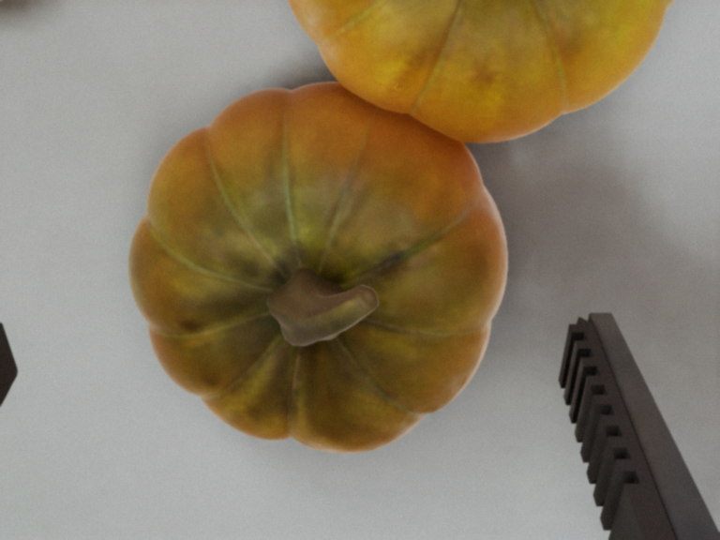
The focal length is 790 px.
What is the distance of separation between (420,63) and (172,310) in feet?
0.22

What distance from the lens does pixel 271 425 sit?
164 mm

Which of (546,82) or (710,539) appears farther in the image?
(546,82)

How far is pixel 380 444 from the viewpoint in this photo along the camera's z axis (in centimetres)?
16.8

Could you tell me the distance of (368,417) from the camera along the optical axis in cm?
15.9

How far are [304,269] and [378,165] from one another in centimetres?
2.5

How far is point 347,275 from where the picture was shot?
152 millimetres

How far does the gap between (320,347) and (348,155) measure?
3.9 centimetres

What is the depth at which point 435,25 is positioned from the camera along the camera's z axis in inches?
5.37

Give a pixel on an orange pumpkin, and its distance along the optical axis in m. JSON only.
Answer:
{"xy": [323, 332], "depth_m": 0.137}

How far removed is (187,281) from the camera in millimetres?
152

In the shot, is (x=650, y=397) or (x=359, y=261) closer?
(x=650, y=397)

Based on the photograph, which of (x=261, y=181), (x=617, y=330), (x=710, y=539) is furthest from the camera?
(x=261, y=181)

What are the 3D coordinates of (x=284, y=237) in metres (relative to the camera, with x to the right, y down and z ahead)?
(-0.014, -0.006, 0.151)

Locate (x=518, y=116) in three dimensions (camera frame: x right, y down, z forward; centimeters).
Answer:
(3.0, -2.9, 14.7)

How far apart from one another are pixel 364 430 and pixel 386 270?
0.03 meters

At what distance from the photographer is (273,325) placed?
0.16 meters

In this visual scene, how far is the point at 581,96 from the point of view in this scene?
148 millimetres
